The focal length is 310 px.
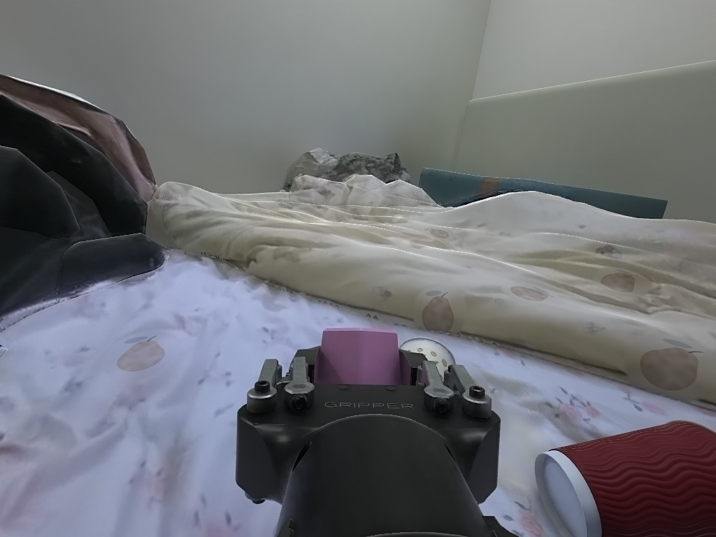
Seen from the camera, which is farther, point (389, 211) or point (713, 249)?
point (389, 211)

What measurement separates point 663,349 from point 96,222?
41.37 inches

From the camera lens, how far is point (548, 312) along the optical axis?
0.47 meters

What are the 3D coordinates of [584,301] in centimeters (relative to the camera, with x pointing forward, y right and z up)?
(53.8, 38.7, -5.7)

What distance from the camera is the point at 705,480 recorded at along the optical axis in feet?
0.74

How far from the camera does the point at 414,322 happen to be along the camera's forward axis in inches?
20.31

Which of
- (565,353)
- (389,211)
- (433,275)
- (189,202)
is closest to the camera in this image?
(565,353)

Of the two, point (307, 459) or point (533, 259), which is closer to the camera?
point (307, 459)

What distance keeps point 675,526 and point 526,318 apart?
271mm

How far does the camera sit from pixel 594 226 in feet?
2.60

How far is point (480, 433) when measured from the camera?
102 millimetres

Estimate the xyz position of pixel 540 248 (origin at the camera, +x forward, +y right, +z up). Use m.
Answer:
(0.717, 0.415, 0.045)

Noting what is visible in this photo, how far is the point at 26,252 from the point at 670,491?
30.73 inches

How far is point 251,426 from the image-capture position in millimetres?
101

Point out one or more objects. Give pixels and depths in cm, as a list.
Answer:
- cream pear print duvet (643, 303): 55.1 cm

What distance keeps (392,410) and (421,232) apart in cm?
80.3

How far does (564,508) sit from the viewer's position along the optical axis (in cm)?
25.5

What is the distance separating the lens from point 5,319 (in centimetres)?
39.4
